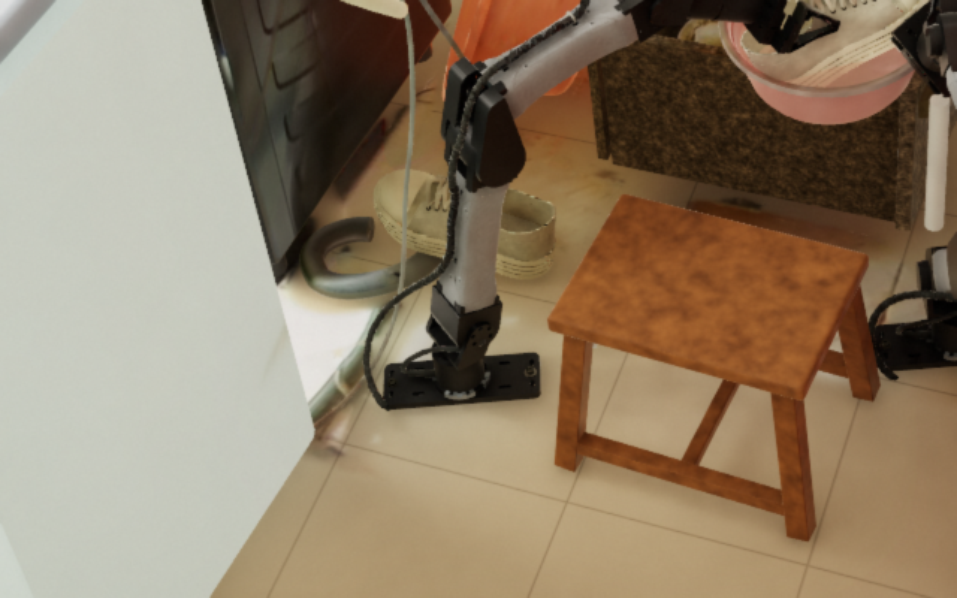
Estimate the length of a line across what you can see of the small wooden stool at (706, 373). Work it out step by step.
True size: about 31.6 cm
Edges: (674, 482), (752, 225)
Size in the image = sqrt((752 - 674)^2 + (482 - 225)^2) = 269 px
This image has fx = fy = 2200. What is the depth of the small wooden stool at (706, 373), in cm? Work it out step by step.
Distance from the camera = focal length * true size / size in the image = 2200 * 31.6 / 269 = 258.4 cm
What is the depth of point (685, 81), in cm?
286.5
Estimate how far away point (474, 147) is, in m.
2.498
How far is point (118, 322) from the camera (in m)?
2.250
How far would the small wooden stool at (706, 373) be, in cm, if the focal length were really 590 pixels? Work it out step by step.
Distance from the camera = focal length * true size / size in the image = 590 * 31.6 / 269 = 69.3 cm
